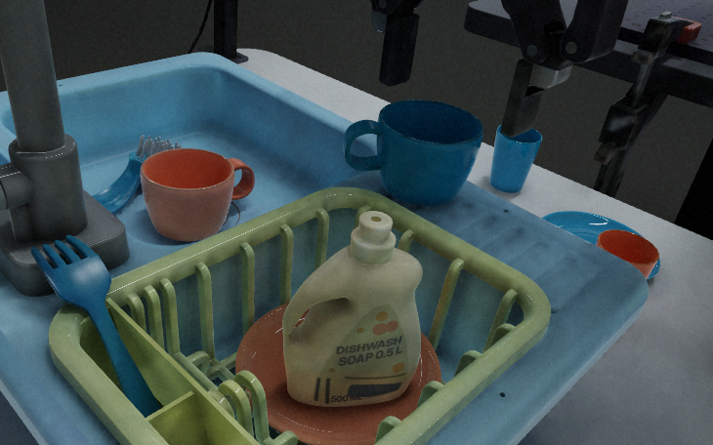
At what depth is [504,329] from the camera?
0.278 m

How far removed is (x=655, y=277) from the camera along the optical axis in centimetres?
51.1

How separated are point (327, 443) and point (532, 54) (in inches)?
7.58

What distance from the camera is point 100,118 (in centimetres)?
47.0

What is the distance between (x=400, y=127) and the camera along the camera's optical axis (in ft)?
1.249

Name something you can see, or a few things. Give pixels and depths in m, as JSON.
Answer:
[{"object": "orange cup", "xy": [185, 213], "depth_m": 0.396}, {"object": "blue fork", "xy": [93, 280], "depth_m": 0.263}, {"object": "small blue cup", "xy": [517, 155], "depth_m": 0.572}, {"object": "cream bottle", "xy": [370, 330], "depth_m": 0.274}, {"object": "yellow green drainer basket", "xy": [72, 341], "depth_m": 0.244}]

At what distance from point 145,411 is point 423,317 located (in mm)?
156

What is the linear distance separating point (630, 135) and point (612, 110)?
2.9 centimetres

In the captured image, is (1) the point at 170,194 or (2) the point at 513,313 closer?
(2) the point at 513,313

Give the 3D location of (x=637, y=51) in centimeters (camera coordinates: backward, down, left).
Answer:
(-57.4, -15.1, -24.7)

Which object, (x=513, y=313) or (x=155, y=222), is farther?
(x=155, y=222)

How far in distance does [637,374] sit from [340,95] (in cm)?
45.8

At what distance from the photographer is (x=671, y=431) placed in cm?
38.0

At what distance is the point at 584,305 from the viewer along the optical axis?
30.4 centimetres

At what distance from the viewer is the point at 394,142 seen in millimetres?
339

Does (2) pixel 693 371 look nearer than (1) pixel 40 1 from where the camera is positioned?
No

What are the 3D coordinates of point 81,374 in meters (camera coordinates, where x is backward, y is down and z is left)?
(-0.230, 0.054, 0.097)

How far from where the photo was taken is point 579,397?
39.5cm
